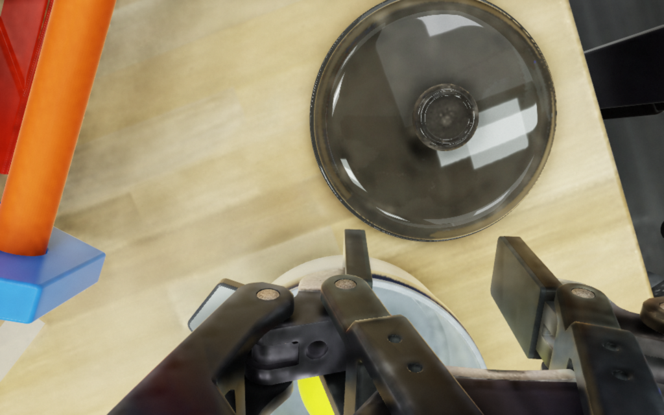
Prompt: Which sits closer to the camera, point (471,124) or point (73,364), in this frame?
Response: point (471,124)

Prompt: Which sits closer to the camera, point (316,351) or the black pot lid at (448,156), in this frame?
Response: point (316,351)

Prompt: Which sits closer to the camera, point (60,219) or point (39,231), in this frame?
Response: point (39,231)

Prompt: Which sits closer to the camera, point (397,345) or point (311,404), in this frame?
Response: point (397,345)

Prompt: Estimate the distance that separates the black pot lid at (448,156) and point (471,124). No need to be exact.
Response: 1 in

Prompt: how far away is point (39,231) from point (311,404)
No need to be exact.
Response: 5 in

